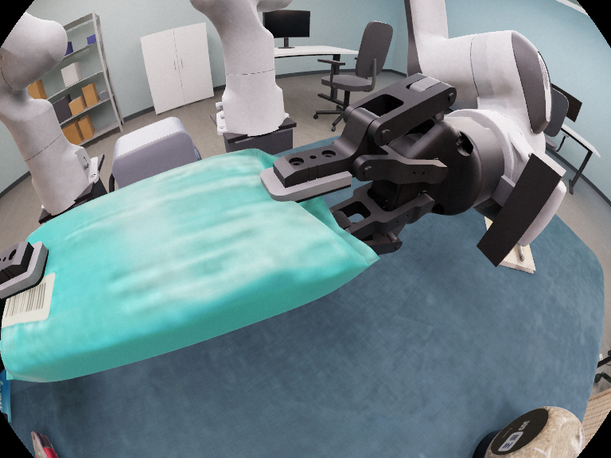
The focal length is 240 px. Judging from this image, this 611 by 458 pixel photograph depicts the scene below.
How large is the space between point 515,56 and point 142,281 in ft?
0.98

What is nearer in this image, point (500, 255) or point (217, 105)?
point (500, 255)

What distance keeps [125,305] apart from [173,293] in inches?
0.73

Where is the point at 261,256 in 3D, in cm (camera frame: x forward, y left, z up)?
(7.8, 1.4, -0.9)

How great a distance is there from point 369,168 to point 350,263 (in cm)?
4.6

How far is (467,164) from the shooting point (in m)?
0.13

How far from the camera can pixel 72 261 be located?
6.8cm

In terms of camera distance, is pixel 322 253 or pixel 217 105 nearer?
pixel 322 253

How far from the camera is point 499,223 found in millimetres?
140

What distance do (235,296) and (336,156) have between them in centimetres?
7.2

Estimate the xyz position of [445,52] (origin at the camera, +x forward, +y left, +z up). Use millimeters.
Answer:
(185, -151, 191)

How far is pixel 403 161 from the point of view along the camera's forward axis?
0.11 meters

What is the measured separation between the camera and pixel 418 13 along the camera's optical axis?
0.19 m

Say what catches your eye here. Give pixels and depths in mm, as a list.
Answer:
- teal green wet wipes pack (143,269): 70 mm

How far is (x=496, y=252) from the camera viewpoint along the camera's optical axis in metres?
0.15

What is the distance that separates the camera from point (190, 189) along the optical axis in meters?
0.10

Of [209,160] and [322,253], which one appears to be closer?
[322,253]

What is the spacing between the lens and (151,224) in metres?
0.08
